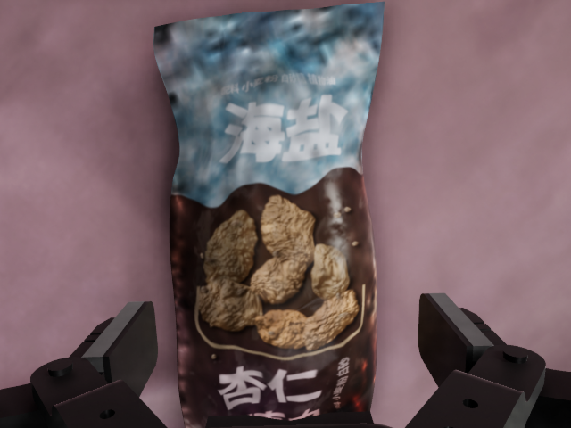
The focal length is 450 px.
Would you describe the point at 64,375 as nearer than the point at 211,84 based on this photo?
Yes

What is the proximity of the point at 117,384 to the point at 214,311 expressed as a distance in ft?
0.334

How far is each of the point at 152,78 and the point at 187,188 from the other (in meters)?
0.051

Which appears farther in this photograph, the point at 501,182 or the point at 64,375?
the point at 501,182

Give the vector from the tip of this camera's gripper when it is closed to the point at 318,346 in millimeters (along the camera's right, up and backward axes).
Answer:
(13, -20, -33)

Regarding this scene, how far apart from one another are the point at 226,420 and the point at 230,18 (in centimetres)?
14.2

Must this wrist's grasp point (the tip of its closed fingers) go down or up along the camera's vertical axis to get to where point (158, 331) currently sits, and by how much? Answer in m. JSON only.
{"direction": "down", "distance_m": 0.021}

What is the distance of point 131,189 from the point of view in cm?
20.0

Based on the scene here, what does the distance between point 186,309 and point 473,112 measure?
0.150 metres

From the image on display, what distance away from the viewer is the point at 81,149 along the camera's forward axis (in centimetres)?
19.6

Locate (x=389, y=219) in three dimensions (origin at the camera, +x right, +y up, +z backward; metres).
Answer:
(0.047, -0.003, -0.204)

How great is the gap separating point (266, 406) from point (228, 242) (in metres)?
0.076

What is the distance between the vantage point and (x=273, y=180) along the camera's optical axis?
0.556 ft

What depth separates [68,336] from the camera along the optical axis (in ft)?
0.705

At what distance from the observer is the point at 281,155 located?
6.69 inches

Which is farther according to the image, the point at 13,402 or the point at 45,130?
the point at 45,130

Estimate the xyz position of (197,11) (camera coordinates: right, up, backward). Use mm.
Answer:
(-36, 83, -185)

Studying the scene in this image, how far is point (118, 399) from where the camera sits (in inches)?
3.17

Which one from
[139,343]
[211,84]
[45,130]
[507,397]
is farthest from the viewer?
[45,130]

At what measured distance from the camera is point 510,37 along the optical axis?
188mm

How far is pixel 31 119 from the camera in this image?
7.59 inches

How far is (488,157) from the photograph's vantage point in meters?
0.198

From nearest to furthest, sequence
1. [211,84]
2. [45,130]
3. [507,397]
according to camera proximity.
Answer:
[507,397] → [211,84] → [45,130]

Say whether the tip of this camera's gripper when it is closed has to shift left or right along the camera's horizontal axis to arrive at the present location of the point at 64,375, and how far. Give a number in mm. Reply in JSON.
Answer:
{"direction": "left", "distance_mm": 48}

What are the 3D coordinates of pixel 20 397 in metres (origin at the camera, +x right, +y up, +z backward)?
(-0.058, -0.040, -0.099)

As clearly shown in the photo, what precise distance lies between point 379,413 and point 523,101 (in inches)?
6.35

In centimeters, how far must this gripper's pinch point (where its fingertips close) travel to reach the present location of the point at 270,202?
4.4
